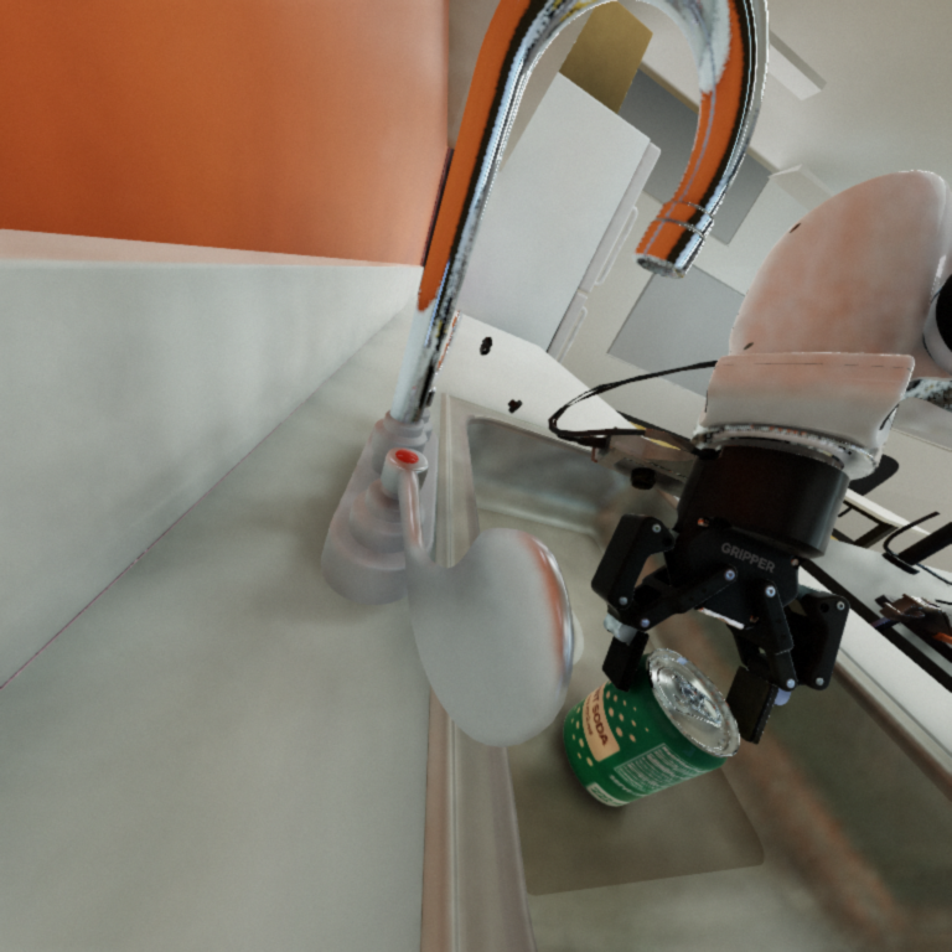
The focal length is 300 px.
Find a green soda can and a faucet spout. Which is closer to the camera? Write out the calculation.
Green soda can: at (676, 734), depth ~ 16.0 cm
Faucet spout: at (522, 39), depth ~ 9.6 cm
Comparison: 9.6 < 16.0
Closer: faucet spout
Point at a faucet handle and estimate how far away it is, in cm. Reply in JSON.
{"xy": [517, 622], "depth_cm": 3.9}
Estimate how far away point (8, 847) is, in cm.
6.7
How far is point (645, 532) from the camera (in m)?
0.18
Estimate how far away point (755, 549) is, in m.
0.18
